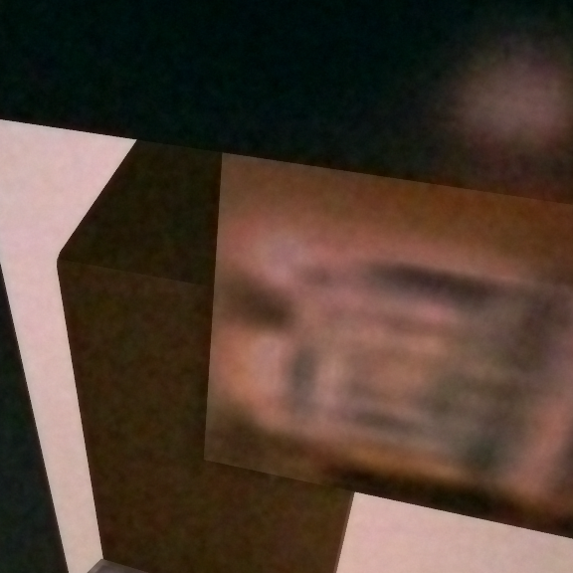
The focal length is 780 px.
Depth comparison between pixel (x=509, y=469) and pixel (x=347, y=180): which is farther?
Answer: pixel (x=509, y=469)
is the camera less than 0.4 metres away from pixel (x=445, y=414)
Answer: Yep
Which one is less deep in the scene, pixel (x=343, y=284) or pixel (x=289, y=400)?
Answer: pixel (x=343, y=284)
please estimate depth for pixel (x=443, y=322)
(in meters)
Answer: 0.183
